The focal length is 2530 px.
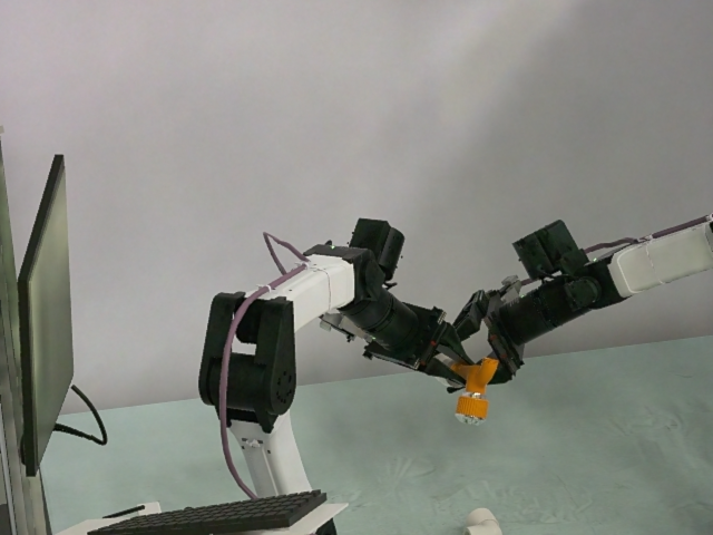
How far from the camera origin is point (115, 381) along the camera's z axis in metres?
3.714

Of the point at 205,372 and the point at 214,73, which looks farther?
the point at 214,73

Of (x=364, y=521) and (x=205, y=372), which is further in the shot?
(x=364, y=521)

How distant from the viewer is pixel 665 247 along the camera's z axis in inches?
119.72

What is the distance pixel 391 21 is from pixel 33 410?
1390 mm

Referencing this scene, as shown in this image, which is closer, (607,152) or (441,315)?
(441,315)

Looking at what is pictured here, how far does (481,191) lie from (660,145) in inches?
10.83

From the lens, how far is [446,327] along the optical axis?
3106 mm

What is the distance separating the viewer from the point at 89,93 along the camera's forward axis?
11.697 feet

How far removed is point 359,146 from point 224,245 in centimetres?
24.3

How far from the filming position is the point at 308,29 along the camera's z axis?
3.589m

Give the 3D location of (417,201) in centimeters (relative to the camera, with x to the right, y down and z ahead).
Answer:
(8.9, -9.7, 370.5)

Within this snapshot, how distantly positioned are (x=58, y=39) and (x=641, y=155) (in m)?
0.877

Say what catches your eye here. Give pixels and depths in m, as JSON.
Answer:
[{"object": "orange water faucet", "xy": [472, 396], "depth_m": 3.105}]

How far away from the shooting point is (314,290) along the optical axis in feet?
9.483

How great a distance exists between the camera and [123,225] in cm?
363.7

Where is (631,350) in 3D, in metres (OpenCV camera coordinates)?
(0.411, 0.124, 3.786)

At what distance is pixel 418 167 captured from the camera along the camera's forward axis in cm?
368.8
